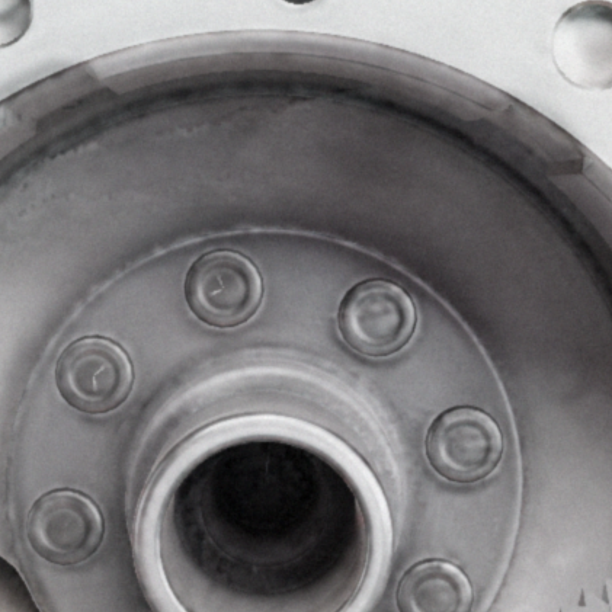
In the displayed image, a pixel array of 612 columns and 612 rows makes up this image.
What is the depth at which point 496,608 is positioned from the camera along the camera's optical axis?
0.215 metres

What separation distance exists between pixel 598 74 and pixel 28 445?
0.273ft

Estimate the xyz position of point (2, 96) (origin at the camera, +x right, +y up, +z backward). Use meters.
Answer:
(-0.031, 0.021, -0.174)

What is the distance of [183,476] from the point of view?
176 millimetres

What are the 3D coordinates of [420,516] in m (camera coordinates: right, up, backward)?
(0.014, -0.026, -0.212)

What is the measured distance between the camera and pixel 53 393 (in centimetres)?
21.0

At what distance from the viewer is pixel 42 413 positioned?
210mm

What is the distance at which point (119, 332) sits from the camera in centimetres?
21.0

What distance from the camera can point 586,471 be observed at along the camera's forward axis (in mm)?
214

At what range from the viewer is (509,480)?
0.212m

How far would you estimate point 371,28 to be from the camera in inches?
6.87

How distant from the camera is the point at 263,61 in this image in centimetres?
18.6

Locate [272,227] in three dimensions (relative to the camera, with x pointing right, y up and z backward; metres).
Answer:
(-0.004, 0.010, -0.210)

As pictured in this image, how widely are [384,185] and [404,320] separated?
0.67 inches

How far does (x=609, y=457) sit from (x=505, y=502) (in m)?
0.015
